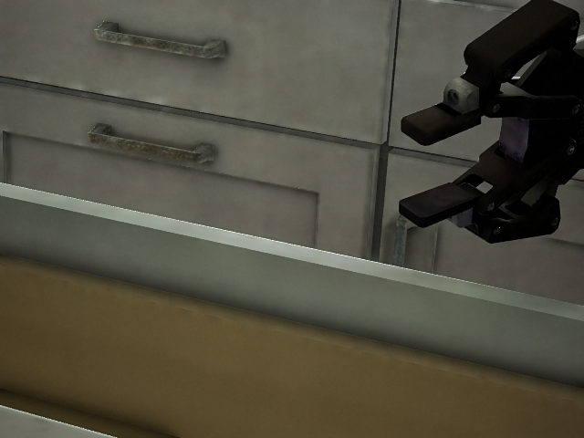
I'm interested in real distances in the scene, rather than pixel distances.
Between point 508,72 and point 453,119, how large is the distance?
0.121ft

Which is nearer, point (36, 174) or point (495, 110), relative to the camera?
point (495, 110)

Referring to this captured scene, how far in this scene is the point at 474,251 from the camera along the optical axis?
53.02 inches

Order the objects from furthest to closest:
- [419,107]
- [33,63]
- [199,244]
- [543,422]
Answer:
[33,63] > [419,107] > [199,244] > [543,422]

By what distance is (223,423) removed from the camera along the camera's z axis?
25.61 inches

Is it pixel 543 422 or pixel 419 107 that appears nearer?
pixel 543 422

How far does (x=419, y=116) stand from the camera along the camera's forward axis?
661 mm

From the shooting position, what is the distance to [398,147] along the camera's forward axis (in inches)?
53.39

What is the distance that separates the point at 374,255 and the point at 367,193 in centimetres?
7.9

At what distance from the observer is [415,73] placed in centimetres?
130.2

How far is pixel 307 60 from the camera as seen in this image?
52.88 inches

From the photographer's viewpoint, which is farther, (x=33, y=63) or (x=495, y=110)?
(x=33, y=63)

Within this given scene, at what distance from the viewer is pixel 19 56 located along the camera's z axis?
58.26 inches

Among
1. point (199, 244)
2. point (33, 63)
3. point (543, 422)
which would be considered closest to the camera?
point (543, 422)

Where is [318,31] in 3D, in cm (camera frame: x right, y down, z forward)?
(2.7, -19.3, 132.9)

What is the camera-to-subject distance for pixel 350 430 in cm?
62.2

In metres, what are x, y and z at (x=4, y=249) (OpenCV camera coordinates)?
(-0.154, 0.016, 0.689)

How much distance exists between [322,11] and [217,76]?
5.66 inches

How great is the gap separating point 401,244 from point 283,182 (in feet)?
0.502

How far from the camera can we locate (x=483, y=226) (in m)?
0.711

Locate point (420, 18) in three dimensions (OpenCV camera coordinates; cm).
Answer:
(12.7, -19.9, 128.2)

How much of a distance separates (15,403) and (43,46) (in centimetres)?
84.1
